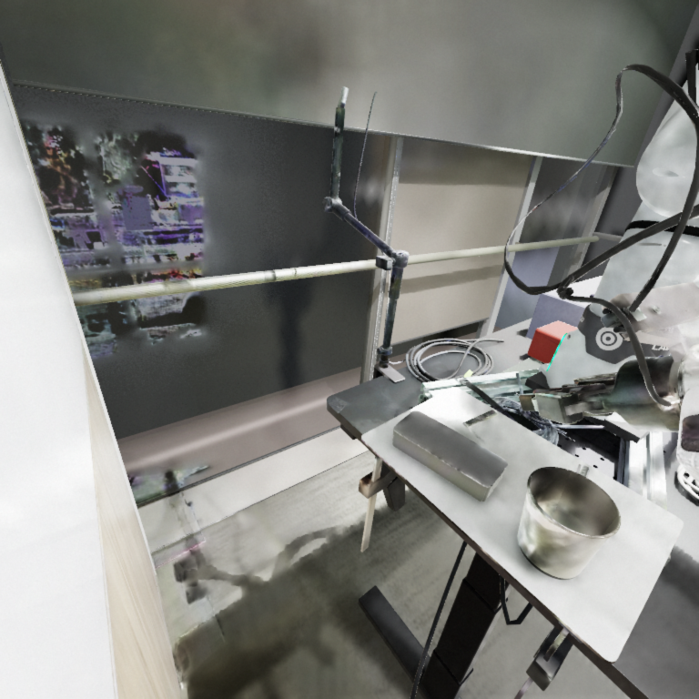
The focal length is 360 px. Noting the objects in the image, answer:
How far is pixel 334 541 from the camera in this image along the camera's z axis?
4.414 ft

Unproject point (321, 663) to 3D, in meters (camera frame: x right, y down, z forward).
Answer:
(-0.079, 0.894, 1.019)

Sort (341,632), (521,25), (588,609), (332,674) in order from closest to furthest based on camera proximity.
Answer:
(588,609), (332,674), (341,632), (521,25)

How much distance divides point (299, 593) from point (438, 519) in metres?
0.61

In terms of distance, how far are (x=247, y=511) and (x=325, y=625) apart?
51.4 cm

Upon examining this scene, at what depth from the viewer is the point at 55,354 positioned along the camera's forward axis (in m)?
0.41

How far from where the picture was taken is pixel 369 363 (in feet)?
5.80

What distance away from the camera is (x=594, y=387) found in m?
0.39

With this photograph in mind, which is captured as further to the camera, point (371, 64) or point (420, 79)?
point (420, 79)

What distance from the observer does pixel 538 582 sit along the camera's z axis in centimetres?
31.9

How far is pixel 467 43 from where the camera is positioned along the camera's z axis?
1187 millimetres

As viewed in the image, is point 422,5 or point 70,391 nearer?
point 70,391

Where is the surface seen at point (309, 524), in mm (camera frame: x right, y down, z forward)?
(-155, 685, 1402)

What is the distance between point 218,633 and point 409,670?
1.830 feet

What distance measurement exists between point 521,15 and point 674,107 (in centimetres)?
129.0

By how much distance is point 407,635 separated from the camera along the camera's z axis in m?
1.02

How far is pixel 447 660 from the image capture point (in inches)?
32.08
